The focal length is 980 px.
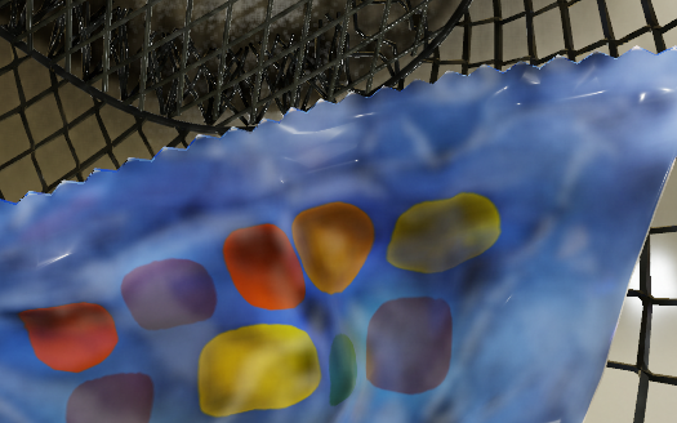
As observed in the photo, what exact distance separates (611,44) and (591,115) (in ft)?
0.27

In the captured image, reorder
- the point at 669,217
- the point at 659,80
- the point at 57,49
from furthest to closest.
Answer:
the point at 669,217, the point at 57,49, the point at 659,80

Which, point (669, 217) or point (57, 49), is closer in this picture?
point (57, 49)

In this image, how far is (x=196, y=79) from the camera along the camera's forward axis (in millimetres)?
213

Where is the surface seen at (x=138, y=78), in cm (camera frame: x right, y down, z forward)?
(-4.5, -3.0, 21.7)

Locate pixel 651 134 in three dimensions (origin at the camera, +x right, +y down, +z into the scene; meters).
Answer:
(0.025, -0.006, 0.081)

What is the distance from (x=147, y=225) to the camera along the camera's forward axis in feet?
0.28

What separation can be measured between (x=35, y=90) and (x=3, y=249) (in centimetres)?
14.3

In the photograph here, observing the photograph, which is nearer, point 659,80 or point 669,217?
point 659,80

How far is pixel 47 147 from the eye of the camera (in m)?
0.23

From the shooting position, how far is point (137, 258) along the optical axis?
0.283ft

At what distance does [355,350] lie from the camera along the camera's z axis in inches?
3.11

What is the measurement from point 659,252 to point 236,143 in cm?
19.0

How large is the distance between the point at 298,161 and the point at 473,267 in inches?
0.74

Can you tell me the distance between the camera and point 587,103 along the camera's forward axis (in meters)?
0.08

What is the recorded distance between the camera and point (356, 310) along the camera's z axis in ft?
0.26

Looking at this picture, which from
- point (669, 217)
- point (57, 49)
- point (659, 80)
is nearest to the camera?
point (659, 80)

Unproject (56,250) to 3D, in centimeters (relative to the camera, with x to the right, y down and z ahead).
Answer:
(-2.5, 0.3, 8.5)

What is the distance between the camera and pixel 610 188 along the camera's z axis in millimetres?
80

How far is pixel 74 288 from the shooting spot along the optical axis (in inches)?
3.37

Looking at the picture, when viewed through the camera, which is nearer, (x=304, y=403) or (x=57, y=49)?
(x=304, y=403)

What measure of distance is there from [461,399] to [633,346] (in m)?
0.21
